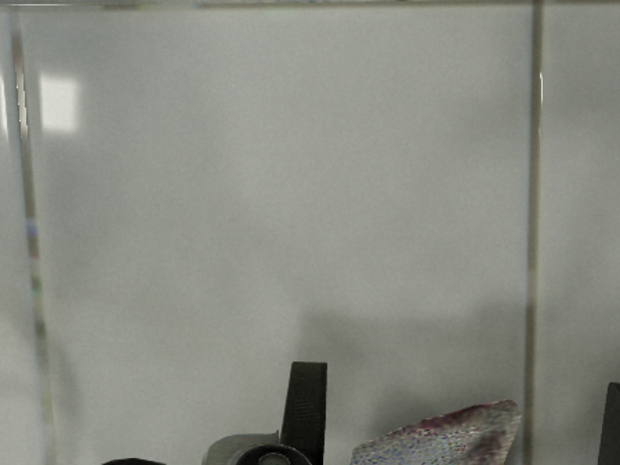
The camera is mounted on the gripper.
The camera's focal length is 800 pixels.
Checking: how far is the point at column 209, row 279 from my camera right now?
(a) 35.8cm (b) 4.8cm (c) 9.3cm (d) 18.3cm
d
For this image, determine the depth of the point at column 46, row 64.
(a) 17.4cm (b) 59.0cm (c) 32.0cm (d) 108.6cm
a
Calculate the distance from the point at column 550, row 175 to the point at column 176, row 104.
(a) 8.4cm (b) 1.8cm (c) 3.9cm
a
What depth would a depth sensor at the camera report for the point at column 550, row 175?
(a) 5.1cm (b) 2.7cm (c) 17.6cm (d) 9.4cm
c
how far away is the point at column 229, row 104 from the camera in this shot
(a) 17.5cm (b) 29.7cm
a
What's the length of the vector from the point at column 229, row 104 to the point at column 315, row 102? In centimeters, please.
1.9cm.
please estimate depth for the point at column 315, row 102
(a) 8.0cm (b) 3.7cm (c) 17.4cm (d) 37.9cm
c
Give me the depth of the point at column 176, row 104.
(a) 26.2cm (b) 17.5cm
b
